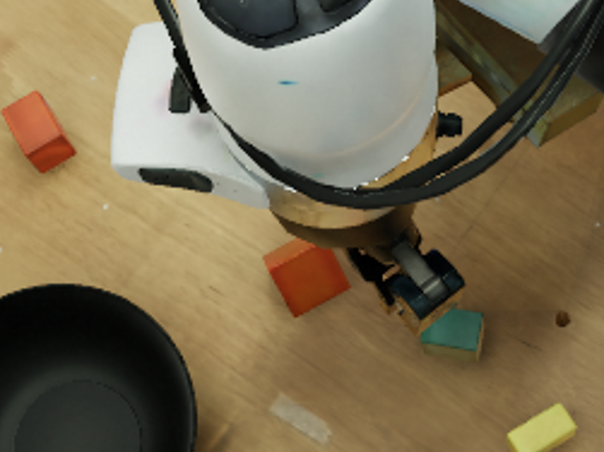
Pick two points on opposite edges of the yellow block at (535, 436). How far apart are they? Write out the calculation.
True size ≈ 3.9 cm
Opposite edges: (512, 451), (569, 416)
Size in the image = √((569 - 512)² + (451 - 416)²) = 67 px
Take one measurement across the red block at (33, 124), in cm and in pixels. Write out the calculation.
True size ≈ 5.0 cm
Opposite edges: (19, 99), (57, 165)
Size in the image = √((57 - 19)² + (165 - 99)²) = 76 px
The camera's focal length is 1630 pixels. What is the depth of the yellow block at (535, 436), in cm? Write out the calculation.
Distance = focal length · true size / size in the image = 1630 · 3.9 / 67 = 94.9 cm
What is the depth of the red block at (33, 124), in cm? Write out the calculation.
Distance = focal length · true size / size in the image = 1630 · 5.0 / 76 = 107.2 cm
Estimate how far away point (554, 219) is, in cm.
101.3
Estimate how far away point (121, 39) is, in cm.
108.5
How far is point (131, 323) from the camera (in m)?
0.98
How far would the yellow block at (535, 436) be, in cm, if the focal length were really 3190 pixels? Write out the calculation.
Distance = focal length · true size / size in the image = 3190 · 3.9 / 67 = 185.7 cm
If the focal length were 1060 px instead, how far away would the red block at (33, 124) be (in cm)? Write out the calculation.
Distance = focal length · true size / size in the image = 1060 · 5.0 / 76 = 69.7 cm
